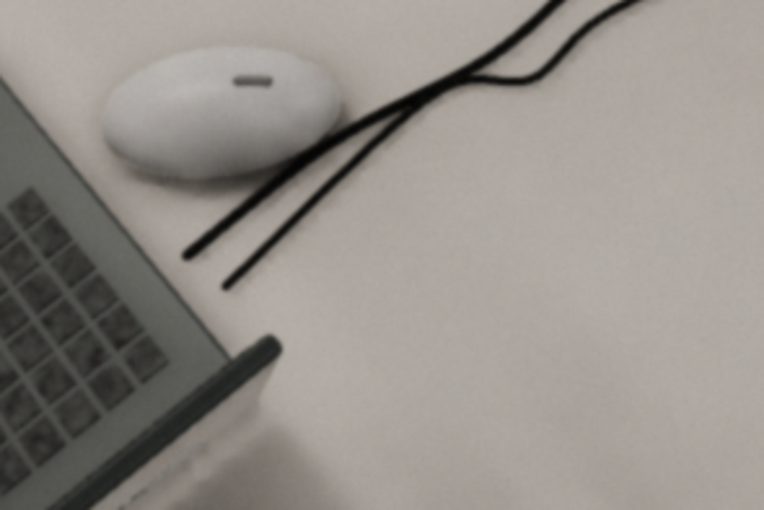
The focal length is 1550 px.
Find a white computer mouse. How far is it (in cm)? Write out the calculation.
Position in the image: (167, 122)
Endpoints: (101, 123), (338, 99)
Apparent size = √((338 − 101)² + (123 − 99)²) = 238 px
True size ≈ 10.5 cm
Distance = focal length × true size ÷ apparent size = 1550 × 10.5 ÷ 238 = 68.4 cm
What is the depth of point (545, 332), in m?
0.599
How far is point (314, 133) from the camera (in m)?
0.659
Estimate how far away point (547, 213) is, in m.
0.626
